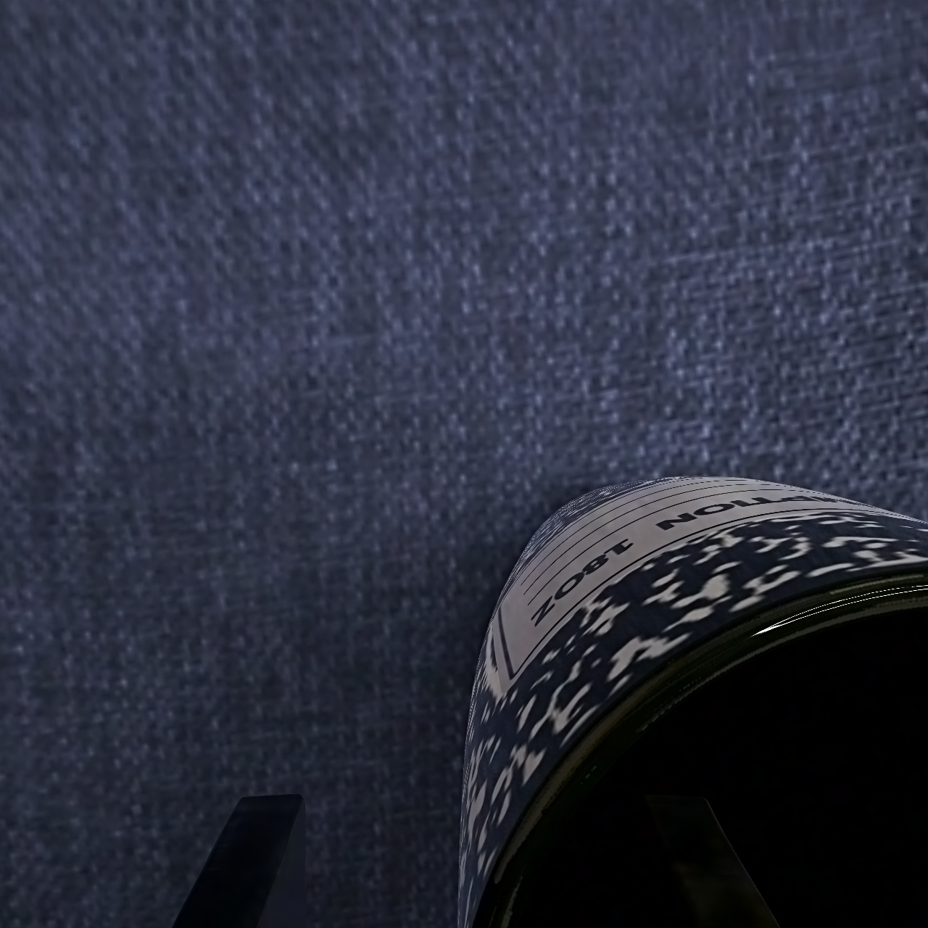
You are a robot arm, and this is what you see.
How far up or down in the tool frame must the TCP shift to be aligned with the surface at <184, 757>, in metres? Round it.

down 0.04

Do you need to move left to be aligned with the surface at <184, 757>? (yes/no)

Yes

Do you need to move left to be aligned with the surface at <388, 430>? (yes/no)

Yes

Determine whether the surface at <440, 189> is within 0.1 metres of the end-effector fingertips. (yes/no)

No

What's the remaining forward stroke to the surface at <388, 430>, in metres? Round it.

0.13

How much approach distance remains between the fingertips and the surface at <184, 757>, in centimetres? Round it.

13

